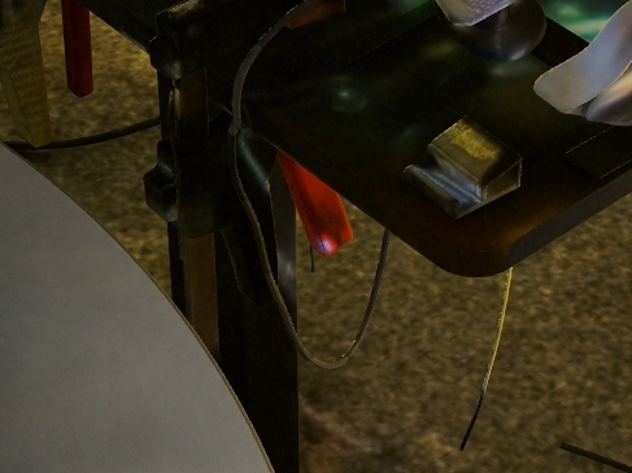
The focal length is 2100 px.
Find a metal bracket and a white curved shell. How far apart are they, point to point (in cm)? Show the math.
Metal bracket: at (470, 184), depth ~ 103.5 cm
White curved shell: at (614, 92), depth ~ 100.2 cm
Offset across the image ~ 8.0 cm
Depth offset = 103.5 - 100.2 = 3.3 cm
Total distance = sqrt(offset across the image**2 + depth offset**2) = sqrt(8.0**2 + 3.3**2) = 8.7 cm
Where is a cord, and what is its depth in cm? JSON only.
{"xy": [256, 52], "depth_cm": 108.9}
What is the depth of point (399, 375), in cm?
209.7
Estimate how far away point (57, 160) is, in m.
2.352
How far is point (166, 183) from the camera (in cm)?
113.3
